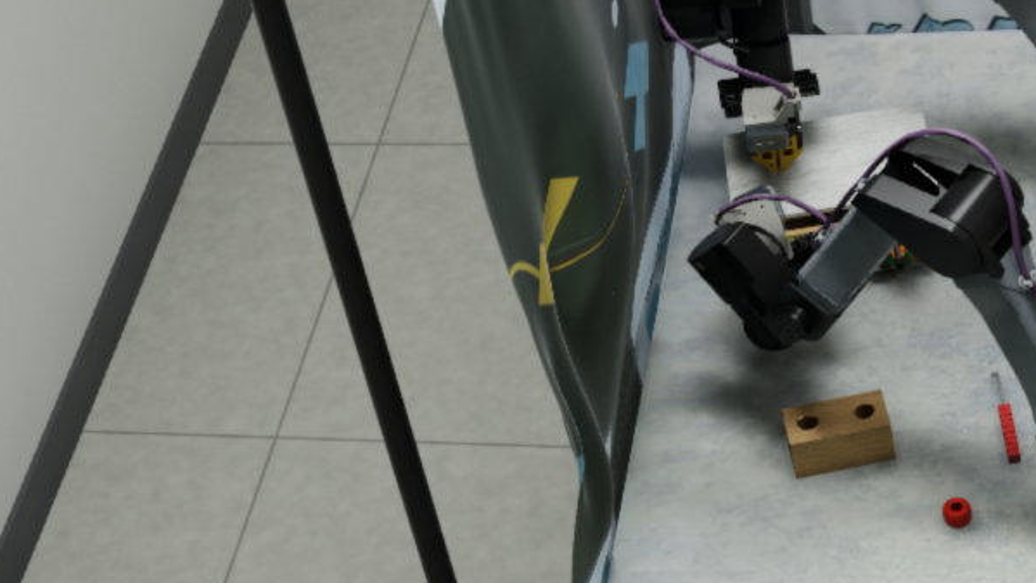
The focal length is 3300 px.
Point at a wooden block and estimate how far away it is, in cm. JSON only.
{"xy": [834, 447], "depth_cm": 323.7}
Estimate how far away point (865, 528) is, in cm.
319.8
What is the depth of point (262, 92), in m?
5.083
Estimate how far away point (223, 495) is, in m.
4.462
